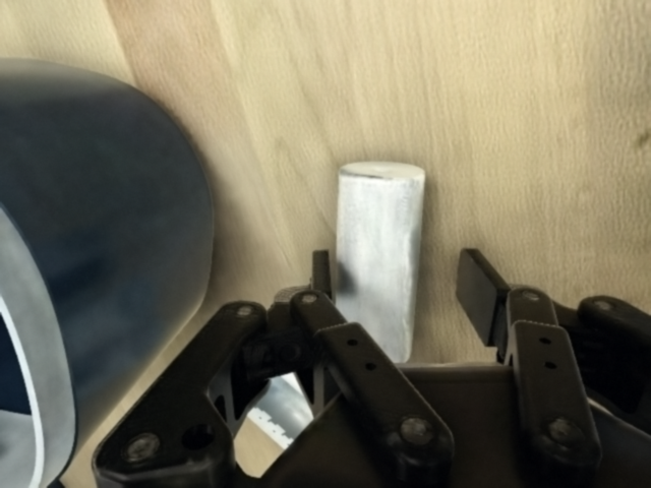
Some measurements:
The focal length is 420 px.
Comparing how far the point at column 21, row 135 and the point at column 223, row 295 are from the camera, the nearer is the point at column 21, row 135.
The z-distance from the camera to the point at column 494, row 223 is 17.0 centimetres.
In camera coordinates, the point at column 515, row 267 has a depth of 17.6 centimetres.
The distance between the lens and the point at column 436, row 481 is 6.8 centimetres.
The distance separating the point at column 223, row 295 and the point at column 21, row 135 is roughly 11.7 centimetres.
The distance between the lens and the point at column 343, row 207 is 15.3 centimetres.
